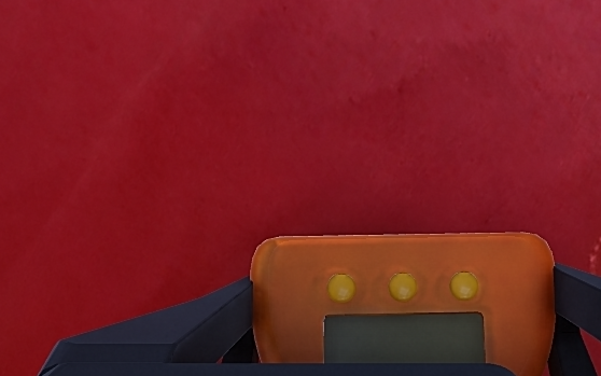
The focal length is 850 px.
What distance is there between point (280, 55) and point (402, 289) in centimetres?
14.0

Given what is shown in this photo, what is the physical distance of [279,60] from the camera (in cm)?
30.2

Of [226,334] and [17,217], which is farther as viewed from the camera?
[17,217]

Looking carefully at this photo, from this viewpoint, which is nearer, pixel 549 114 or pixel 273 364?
pixel 273 364

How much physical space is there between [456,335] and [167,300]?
0.13m

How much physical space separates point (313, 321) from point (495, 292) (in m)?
0.04

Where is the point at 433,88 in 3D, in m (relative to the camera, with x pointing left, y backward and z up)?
(-0.046, -0.295, 0.034)

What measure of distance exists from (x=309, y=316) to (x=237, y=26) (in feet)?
0.49

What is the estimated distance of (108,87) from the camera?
306 mm

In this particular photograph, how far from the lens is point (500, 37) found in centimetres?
29.7

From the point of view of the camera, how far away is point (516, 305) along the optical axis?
7.22 inches

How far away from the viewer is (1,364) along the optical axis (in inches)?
11.19

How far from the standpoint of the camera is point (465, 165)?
28.7cm

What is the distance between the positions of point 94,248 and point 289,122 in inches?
3.07

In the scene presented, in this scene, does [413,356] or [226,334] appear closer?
[226,334]

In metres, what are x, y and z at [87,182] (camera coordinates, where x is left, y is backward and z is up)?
(0.072, -0.298, 0.002)

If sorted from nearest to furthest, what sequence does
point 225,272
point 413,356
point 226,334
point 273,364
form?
1. point 273,364
2. point 226,334
3. point 413,356
4. point 225,272

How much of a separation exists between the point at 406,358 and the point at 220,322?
47 mm

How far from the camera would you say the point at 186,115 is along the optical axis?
300 millimetres

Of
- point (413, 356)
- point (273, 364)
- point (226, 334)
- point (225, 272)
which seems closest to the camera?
point (273, 364)

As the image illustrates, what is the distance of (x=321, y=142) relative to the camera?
0.963 feet

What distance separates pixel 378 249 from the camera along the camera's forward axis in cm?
19.0

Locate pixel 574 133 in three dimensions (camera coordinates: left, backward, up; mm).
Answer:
(-93, -286, 19)
